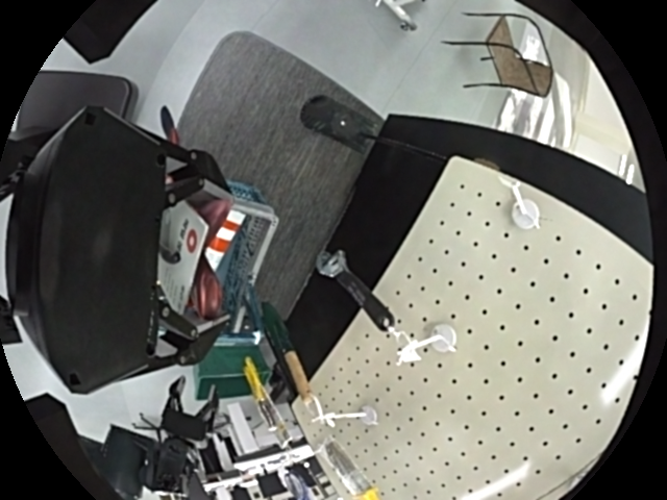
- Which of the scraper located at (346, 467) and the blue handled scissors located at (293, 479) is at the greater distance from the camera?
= blue handled scissors
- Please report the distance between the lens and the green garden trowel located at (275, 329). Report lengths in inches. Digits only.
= 15.8
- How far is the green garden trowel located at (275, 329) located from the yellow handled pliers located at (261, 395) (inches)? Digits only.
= 6.3
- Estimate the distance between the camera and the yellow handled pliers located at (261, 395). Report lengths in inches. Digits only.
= 16.0
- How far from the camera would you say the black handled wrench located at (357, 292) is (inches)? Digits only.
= 10.6
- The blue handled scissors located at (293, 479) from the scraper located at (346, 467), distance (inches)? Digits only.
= 7.1
